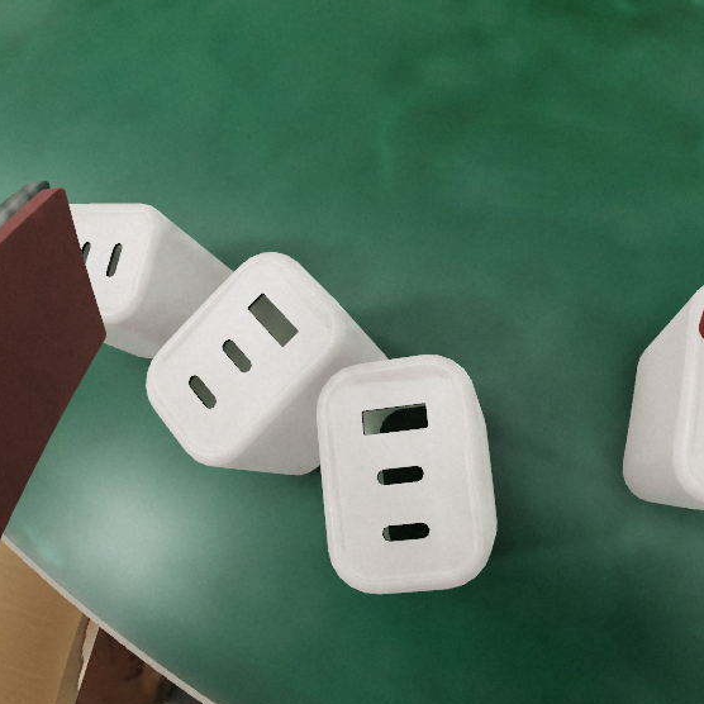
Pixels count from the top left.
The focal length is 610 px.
Which is more close to camera, the surface at (293, 417) or the surface at (161, 686)?
Options: the surface at (161, 686) | the surface at (293, 417)
the surface at (293, 417)

Which is more close to camera, the surface at (32, 339) or the white charger at (228, 386)?
Options: the white charger at (228, 386) | the surface at (32, 339)
the surface at (32, 339)

Which is more close to camera, the surface at (152, 676) or the surface at (300, 451)?
Options: the surface at (300, 451) | the surface at (152, 676)
the surface at (300, 451)

What depth does the camera see the surface at (689, 305) at?
Options: 6.4 centimetres | 4.1 centimetres | 10.2 centimetres | 2.6 centimetres
10.2 centimetres

How far from the camera would you say the surface at (256, 445) is?
Options: 19.2 centimetres | 4.5 centimetres | 7.3 centimetres | 11.8 centimetres
11.8 centimetres

